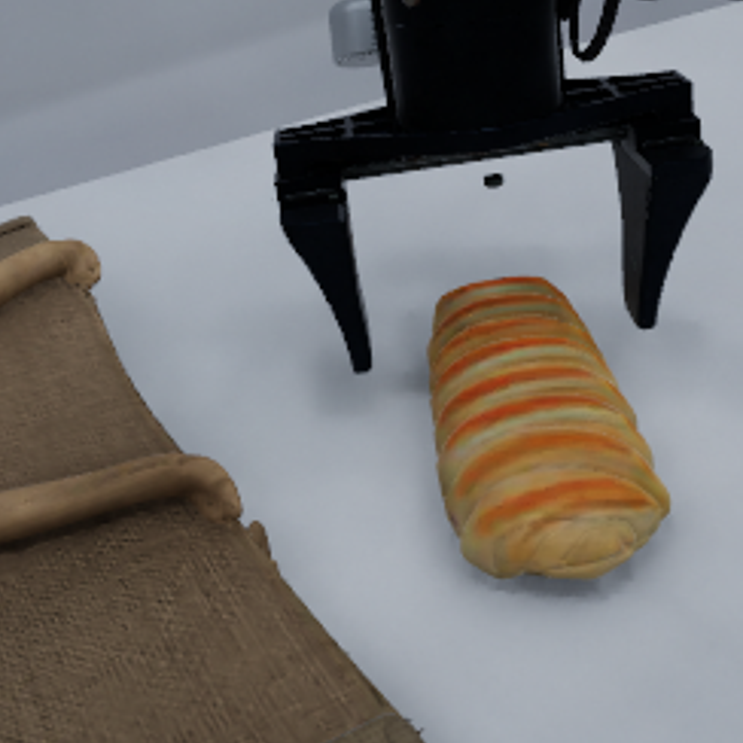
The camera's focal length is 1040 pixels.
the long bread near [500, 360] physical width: 67 millimeters
